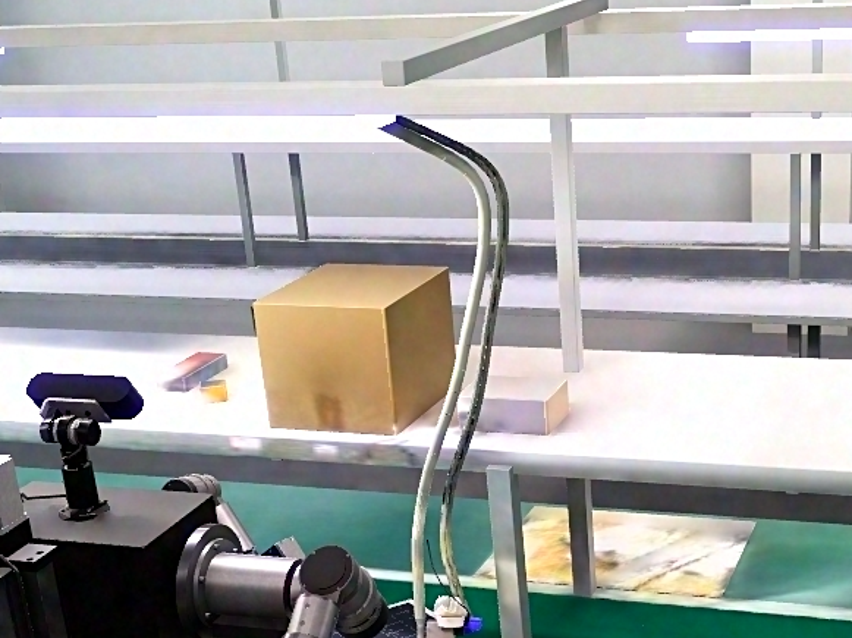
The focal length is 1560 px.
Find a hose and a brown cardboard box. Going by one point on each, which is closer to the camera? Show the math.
Hose: at (477, 184), depth ≈ 207.3 cm
Brown cardboard box: at (330, 361), depth ≈ 244.2 cm
Comparison: 207.3 < 244.2
Answer: hose
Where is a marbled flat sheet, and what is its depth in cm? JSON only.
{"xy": [657, 539], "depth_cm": 310.2}
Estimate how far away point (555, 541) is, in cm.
311.5
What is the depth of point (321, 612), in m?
1.901
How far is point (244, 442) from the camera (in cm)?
251.0
